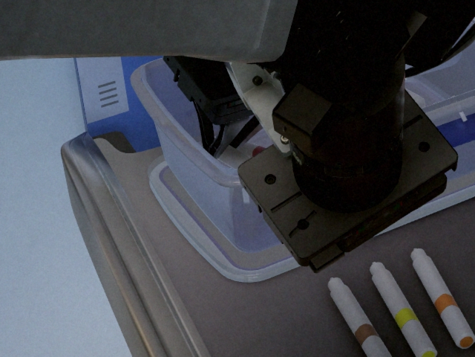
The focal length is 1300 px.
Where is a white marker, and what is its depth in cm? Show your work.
Position in the image: (390, 291)
Edges: (393, 316), (410, 305)
Span in pixels = sqrt((410 - 393)^2 + (316 - 305)^2) = 20 px
Actual span: about 1.3 cm
Depth = focal length * actual span / span in pixels = 1300 * 1.3 / 20 = 84.5 cm
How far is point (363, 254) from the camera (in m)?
0.938
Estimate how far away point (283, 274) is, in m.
0.928
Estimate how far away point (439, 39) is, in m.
0.601
